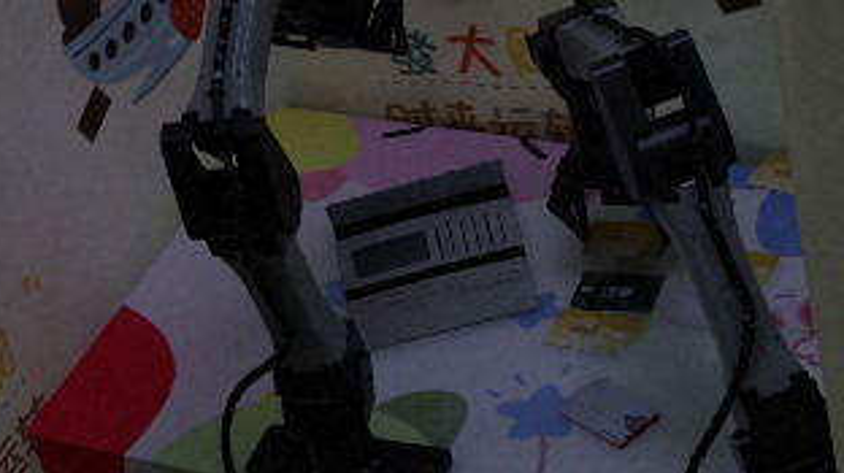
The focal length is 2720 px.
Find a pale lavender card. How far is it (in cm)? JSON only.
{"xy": [615, 414], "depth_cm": 259.3}
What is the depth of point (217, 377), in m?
2.805
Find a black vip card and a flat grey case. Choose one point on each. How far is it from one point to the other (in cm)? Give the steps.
Black vip card: at (647, 287), depth ~ 271.4 cm
Flat grey case: at (463, 214), depth ~ 286.6 cm
Difference in the image plane ~ 18.6 cm
Depth difference = 286.6 - 271.4 = 15.2 cm
Total distance = sqrt(difference in the image plane**2 + depth difference**2) = sqrt(18.6**2 + 15.2**2) = 24.0 cm
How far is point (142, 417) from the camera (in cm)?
279.3
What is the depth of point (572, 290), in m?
2.747
